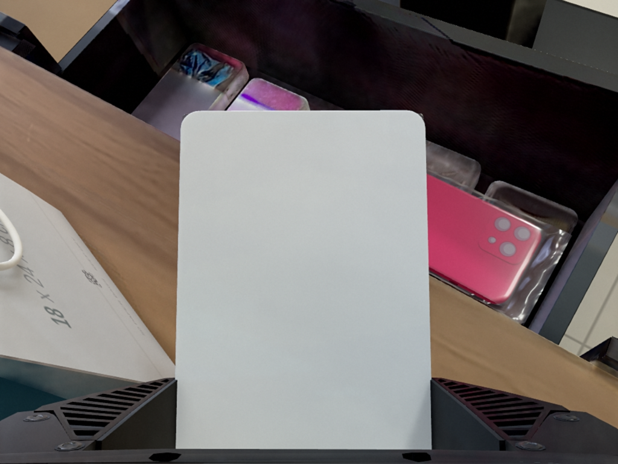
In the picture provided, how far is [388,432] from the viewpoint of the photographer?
0.550ft

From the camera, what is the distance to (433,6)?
674 millimetres

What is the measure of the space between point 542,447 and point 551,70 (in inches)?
13.35

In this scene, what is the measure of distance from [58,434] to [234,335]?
0.066m

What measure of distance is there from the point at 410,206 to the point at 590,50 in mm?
867

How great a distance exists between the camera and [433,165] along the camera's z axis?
51.7 centimetres

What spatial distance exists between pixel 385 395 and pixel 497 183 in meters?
0.377

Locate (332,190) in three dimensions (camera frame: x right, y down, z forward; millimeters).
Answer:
(8, -14, 175)

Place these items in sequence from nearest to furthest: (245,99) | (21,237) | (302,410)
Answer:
(302,410) < (21,237) < (245,99)

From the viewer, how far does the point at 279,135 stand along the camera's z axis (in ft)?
0.581

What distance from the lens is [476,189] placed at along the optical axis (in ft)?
1.727

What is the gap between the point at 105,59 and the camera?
1.896 feet

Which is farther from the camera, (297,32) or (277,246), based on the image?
(297,32)

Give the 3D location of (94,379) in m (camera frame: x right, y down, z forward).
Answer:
(-0.101, 0.070, 0.253)

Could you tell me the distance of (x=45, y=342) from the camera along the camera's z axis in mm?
224

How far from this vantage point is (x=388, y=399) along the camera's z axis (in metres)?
0.169

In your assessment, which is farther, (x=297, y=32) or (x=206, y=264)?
(x=297, y=32)
